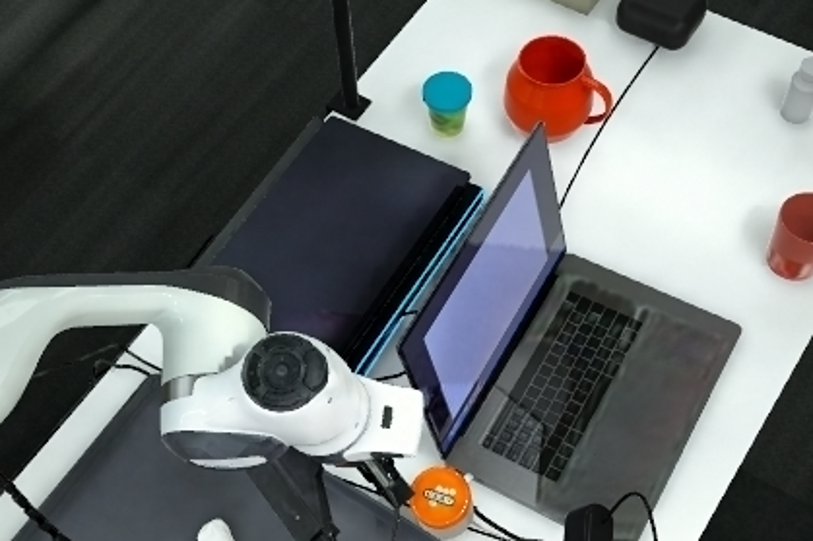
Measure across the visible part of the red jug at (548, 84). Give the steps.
Actual size ≈ 14.4 cm
Edge pixels: (527, 42), (573, 133)
Apparent size = √((573 − 527)² + (133 − 42)²) = 102 px
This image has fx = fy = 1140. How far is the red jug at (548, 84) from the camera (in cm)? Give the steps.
Depth = focal length × actual size ÷ apparent size = 1140 × 14.4 ÷ 102 = 160.9 cm
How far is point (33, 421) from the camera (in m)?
2.36
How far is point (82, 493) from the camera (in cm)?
144.0
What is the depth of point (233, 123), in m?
2.72
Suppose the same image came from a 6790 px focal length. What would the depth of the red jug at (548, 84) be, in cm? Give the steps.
Depth = focal length × actual size ÷ apparent size = 6790 × 14.4 ÷ 102 = 958.6 cm
